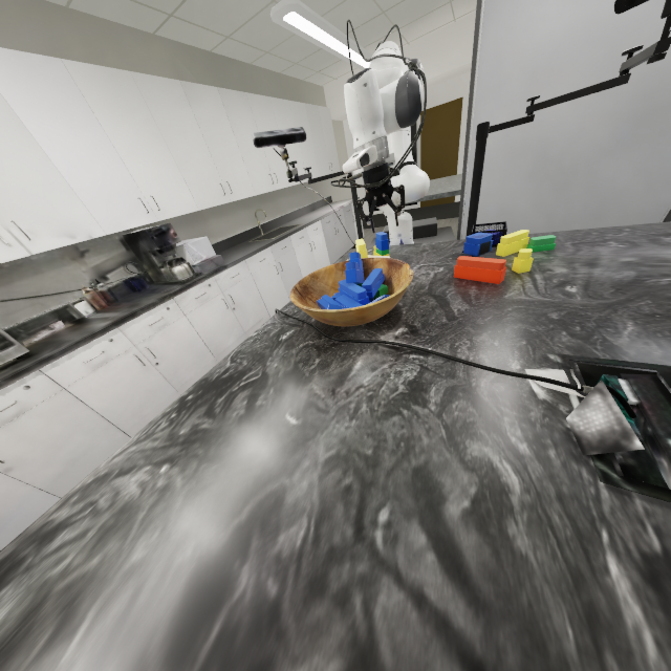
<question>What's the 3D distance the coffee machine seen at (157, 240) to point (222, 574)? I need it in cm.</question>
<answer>approx. 221.1 cm</answer>
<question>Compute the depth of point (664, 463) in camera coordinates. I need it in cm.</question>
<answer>approx. 27.1 cm</answer>
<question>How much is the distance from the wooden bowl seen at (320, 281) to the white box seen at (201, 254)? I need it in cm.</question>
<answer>approx. 185.6 cm</answer>
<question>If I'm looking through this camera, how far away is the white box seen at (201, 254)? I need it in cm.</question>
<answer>approx. 208.1 cm</answer>
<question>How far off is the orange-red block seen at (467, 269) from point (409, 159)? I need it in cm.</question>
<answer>approx. 59.8 cm</answer>
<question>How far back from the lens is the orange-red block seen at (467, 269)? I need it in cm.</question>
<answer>approx. 67.3 cm</answer>
